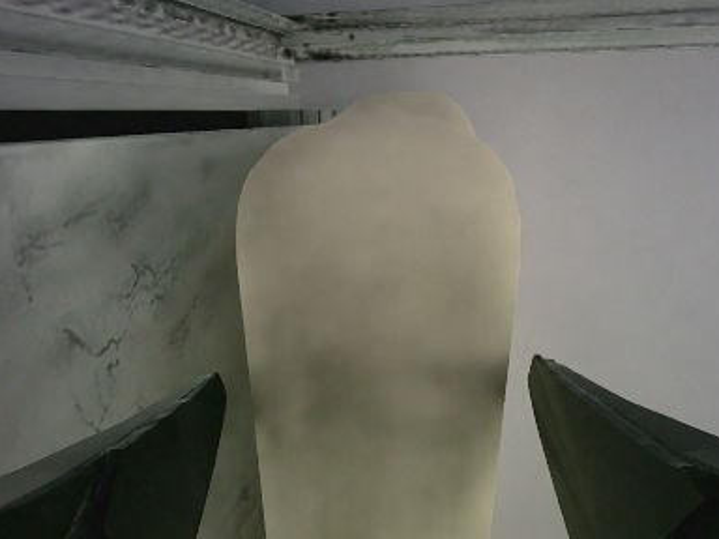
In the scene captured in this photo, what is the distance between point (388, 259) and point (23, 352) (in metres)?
0.104

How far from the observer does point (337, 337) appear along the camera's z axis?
0.403 ft

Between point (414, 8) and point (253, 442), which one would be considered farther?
point (414, 8)

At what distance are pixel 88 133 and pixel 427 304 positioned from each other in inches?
7.75

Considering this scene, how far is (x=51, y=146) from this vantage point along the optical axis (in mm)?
148

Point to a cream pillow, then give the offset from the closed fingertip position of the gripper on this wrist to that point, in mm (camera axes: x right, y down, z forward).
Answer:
(414,373), offset (9, 0, -15)

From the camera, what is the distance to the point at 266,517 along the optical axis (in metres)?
0.159

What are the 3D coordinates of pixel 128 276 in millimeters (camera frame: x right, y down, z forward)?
(-77, 2, 179)

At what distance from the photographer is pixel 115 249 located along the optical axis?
0.567ft

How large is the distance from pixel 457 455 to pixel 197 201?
142 millimetres

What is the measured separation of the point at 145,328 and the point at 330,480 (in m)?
0.092

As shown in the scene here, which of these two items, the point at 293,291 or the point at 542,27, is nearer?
the point at 293,291

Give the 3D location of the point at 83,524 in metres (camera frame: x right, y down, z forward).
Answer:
(-0.044, 0.041, 0.086)

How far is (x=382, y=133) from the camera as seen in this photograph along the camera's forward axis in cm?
12.5

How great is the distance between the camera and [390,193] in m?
0.115

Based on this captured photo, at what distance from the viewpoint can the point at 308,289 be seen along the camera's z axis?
120mm

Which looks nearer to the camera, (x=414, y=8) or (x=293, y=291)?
(x=293, y=291)

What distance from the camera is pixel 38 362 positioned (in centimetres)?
14.9
